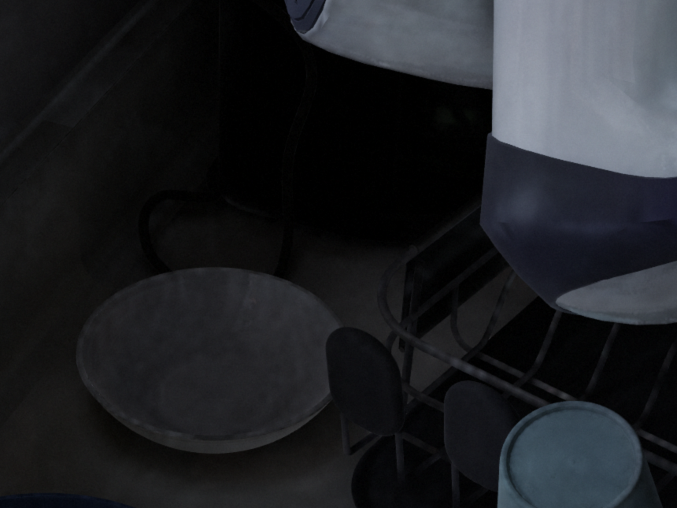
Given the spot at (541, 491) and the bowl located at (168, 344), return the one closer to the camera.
In this photo, of the spot at (541, 491) and the bowl located at (168, 344), the one closer to the camera is the spot at (541, 491).
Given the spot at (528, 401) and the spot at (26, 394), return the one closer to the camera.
In this photo, of the spot at (528, 401) and the spot at (26, 394), the one closer to the camera is the spot at (528, 401).
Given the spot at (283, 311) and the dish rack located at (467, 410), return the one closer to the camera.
In this photo, of the spot at (283, 311) and the dish rack located at (467, 410), the one closer to the camera is the dish rack located at (467, 410).
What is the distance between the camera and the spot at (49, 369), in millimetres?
The distance between the lens and the spot at (49, 369) is 1087 mm.
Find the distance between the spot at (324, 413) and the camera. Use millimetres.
The camera depth at the spot at (324, 413) is 1067 mm.
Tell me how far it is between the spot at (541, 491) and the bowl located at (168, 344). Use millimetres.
As the crow flies, the spot at (541, 491) to the bowl located at (168, 344) is 342 mm.
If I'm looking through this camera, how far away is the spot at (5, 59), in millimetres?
The image puts the spot at (5, 59) at a depth of 1052 mm.
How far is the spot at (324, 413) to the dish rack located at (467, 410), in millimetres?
As the crow flies, the spot at (324, 413) to the dish rack located at (467, 410) is 202 mm.
